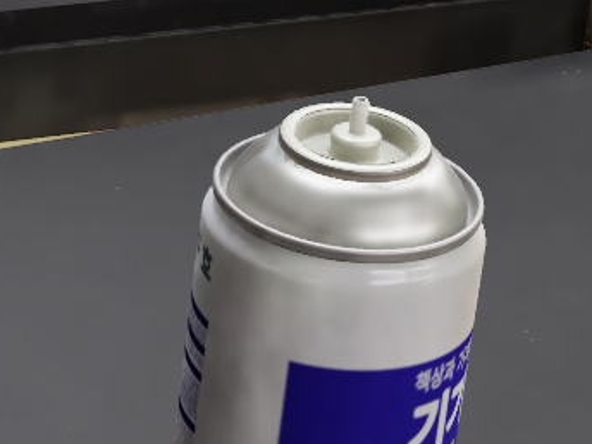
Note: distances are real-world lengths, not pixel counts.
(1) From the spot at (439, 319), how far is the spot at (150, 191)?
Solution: Around 0.38 metres.
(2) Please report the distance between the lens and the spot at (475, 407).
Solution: Around 1.31 metres.
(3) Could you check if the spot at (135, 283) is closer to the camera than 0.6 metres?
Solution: No.
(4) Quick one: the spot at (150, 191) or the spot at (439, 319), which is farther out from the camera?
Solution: The spot at (150, 191).
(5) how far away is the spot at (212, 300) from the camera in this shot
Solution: Around 1.04 metres.
